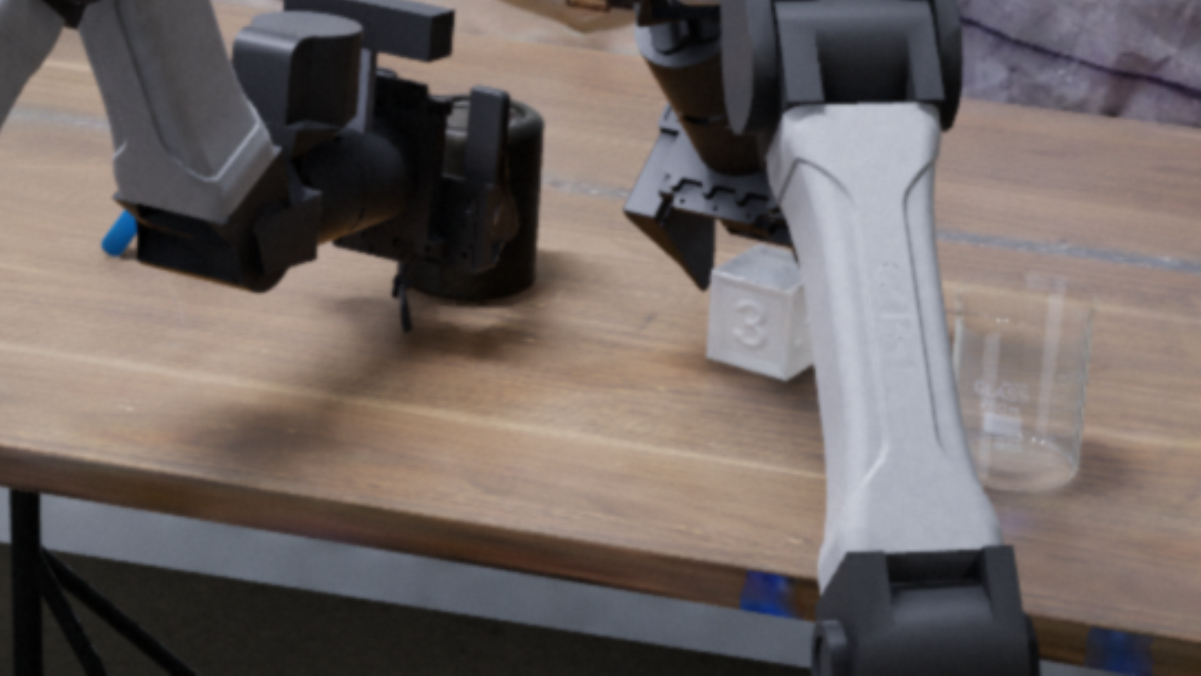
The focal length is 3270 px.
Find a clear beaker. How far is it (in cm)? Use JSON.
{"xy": [1011, 360], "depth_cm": 164.6}
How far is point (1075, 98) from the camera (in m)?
2.248
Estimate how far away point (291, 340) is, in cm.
180.6
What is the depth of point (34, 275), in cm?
187.3
